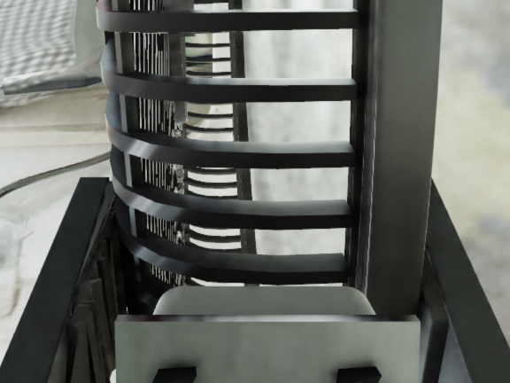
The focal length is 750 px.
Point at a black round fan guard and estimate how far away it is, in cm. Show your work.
Position in the image: (387, 212)
Edge pixels: (269, 8), (269, 284)
Size in the image = 284 - 8 = 276 px
Actual size ≈ 4.9 cm
Depth = focal length * actual size / size in the image = 750 * 4.9 / 276 = 13.3 cm
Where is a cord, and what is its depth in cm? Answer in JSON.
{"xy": [81, 166], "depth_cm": 69.2}
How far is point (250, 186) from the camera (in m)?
0.58
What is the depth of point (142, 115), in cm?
18.0
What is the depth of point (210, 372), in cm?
6.7
